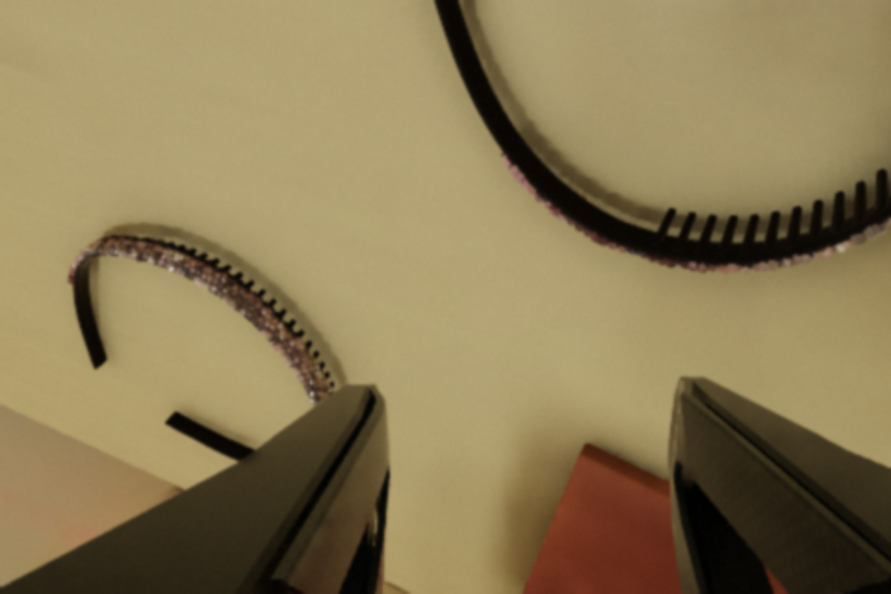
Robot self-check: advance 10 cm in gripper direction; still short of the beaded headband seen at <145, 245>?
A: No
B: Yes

B: Yes

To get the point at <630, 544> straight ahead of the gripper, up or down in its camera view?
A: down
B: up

A: down

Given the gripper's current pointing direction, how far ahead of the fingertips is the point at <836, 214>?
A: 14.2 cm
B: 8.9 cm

B: 8.9 cm

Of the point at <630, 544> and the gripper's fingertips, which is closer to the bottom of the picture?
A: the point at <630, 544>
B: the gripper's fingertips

A: the point at <630, 544>

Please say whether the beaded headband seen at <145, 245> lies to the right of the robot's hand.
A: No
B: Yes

A: No

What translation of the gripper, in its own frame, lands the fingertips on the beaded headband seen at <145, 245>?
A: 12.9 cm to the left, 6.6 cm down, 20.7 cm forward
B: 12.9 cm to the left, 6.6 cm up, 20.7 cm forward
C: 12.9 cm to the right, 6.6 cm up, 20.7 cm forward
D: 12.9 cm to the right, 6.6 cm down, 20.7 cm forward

A: 12.9 cm to the left, 6.6 cm down, 20.7 cm forward

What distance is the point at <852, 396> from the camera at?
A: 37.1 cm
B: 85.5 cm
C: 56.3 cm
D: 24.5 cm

D: 24.5 cm

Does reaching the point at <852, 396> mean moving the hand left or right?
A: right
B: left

A: right

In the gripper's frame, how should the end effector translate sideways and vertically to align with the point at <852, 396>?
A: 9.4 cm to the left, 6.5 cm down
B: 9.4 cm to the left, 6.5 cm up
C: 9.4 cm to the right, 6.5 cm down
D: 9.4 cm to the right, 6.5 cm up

C: 9.4 cm to the right, 6.5 cm down

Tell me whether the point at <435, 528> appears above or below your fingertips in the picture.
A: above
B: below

B: below

